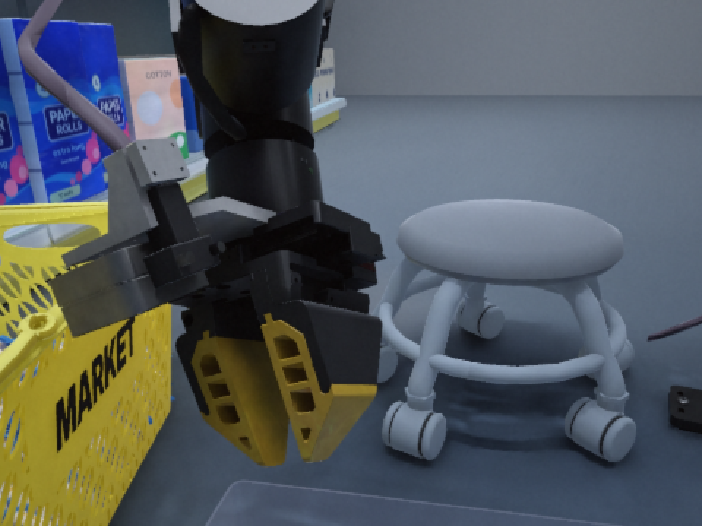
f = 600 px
Q1. Find the real distance, not the image one, between the surface at x=37, y=254 and the yellow plastic basket at x=63, y=420. Round it.
A1. approx. 0.31 m

Q2. distance from camera to the surface at x=340, y=279? Round it.
A2. approx. 0.28 m

Q3. Give me the depth of the surface at x=613, y=206. Round it.
A3. approx. 1.44 m

Q4. What depth does the camera see the yellow plastic basket at x=63, y=420 at? Round it.
A4. approx. 0.41 m

Q5. If you stretched a string from the surface at x=340, y=279 straight to the surface at x=157, y=349, how long would it be? Round it.
A5. approx. 0.39 m

Q6. Does the surface at x=37, y=254 sit beyond the 0.4 m mark from the camera?
A6. yes

Q7. Does the surface at x=89, y=266 appear deeper in the image than the surface at x=439, y=420?
A7. no

Q8. Estimate the distance from the camera to the surface at x=157, y=349. Round it.
A8. approx. 0.61 m

